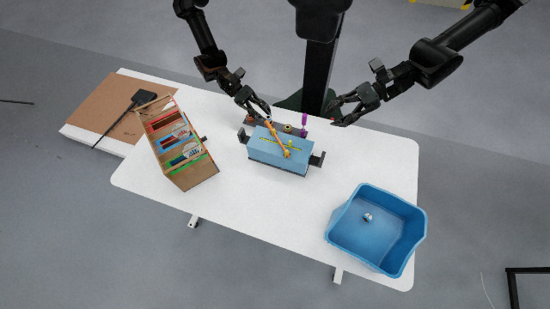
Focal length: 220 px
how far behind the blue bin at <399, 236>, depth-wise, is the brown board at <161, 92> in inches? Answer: Approx. 53.4 inches.
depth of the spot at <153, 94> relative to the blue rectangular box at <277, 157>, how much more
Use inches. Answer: Approx. 47.3 inches.
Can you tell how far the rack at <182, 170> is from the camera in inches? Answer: Approx. 32.0 inches.
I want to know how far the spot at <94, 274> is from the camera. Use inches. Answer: Approx. 57.7 inches.
